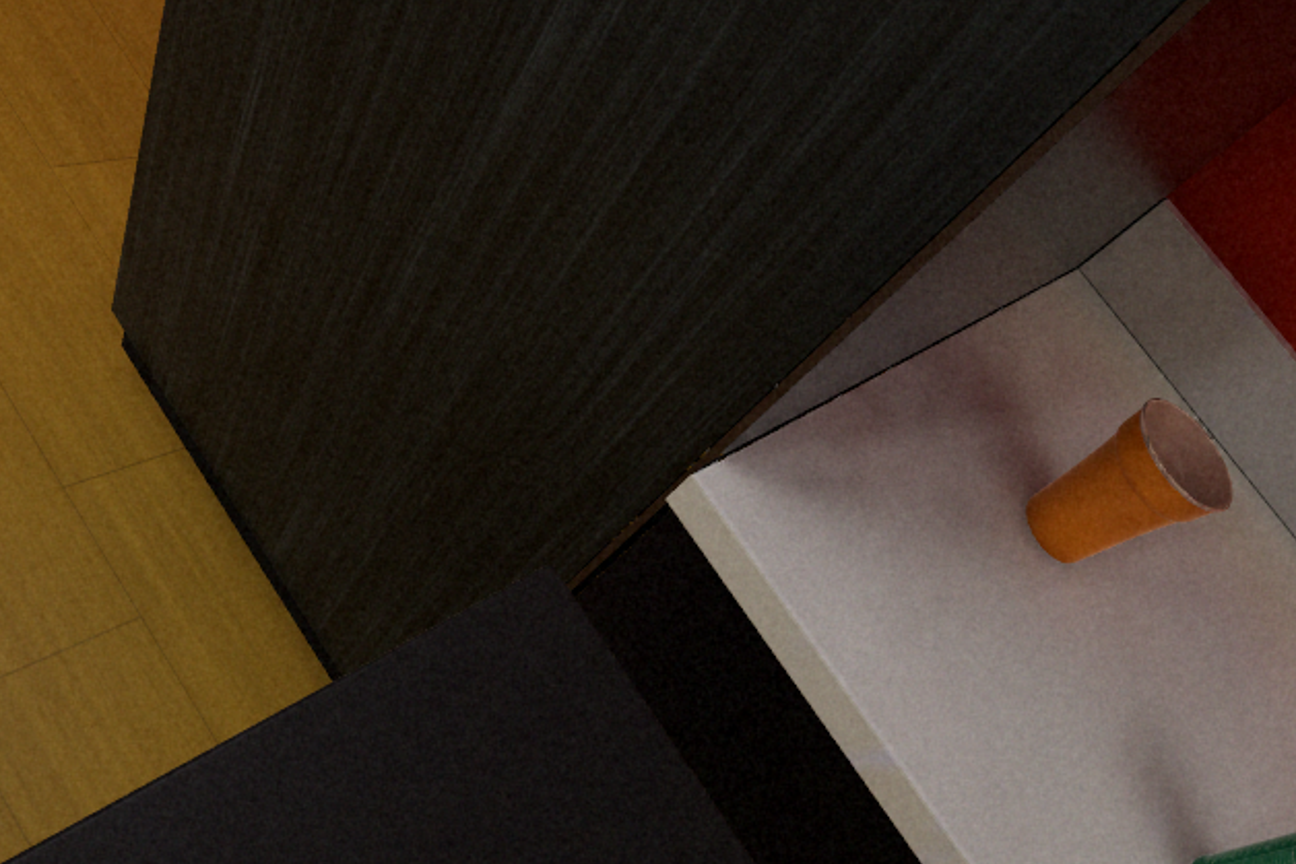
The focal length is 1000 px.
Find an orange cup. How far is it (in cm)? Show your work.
Location: (1131, 495)
Edges: (1059, 560), (1208, 437)
Size in the image = √((1208 - 1059)² + (560 - 437)²) = 193 px
True size ≈ 13.2 cm
Distance = focal length · true size / size in the image = 1000 · 13.2 / 193 = 68.4 cm
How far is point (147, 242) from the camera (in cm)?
101.2
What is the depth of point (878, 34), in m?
0.446
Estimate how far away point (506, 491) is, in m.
0.753
